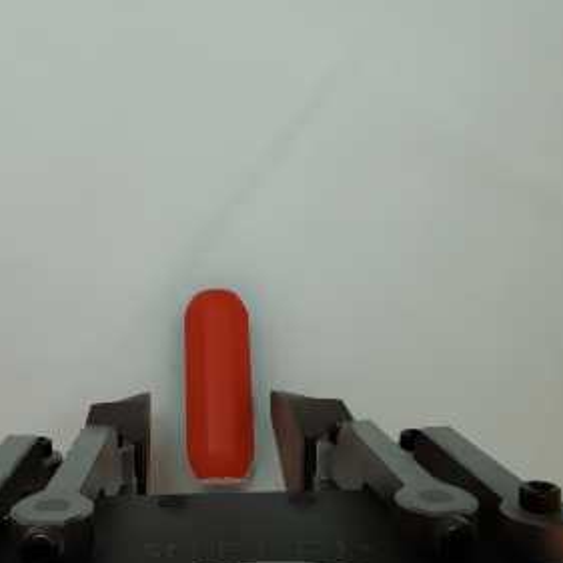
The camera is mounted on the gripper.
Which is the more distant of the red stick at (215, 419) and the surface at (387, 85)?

surface at (387, 85)

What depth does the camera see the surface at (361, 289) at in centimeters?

26.6

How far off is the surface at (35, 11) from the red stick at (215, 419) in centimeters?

15.4

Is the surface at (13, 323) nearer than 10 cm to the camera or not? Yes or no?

no

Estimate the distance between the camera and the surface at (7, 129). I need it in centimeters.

27.4

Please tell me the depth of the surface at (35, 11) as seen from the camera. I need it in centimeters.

29.1

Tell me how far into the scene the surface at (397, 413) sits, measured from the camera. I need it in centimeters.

25.4

